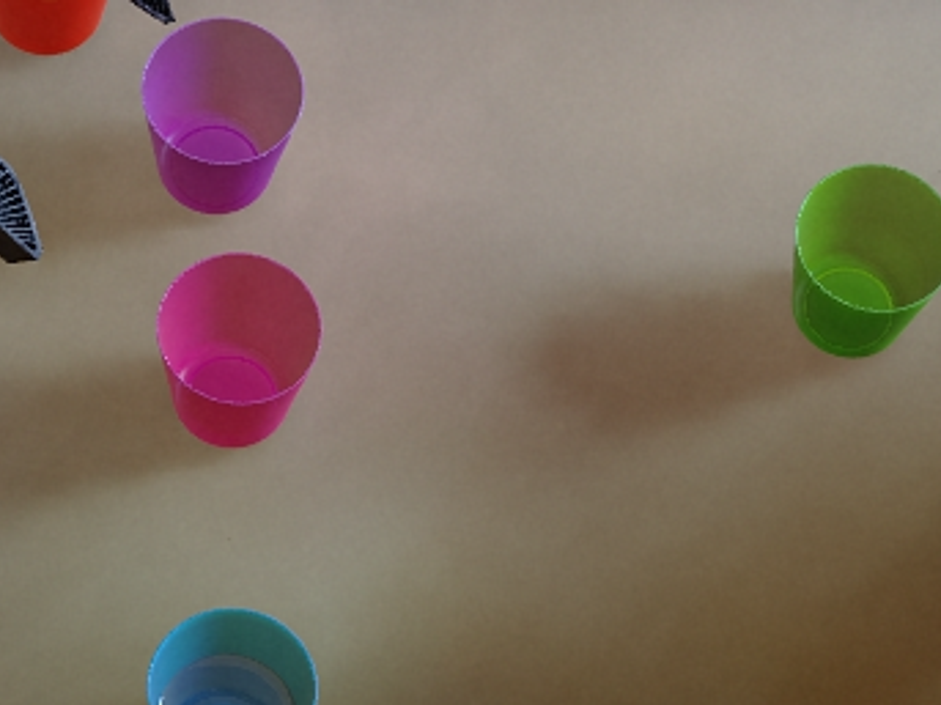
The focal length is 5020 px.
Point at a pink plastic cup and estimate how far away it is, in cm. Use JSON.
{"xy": [226, 322], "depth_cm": 241.7}
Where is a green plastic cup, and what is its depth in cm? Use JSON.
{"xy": [851, 275], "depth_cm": 246.8}
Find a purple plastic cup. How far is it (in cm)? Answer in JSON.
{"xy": [198, 116], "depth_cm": 247.6}
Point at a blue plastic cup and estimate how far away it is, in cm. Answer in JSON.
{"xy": [245, 673], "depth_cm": 233.6}
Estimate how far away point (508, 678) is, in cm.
238.5
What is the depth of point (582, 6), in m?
2.514
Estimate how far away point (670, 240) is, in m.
2.471
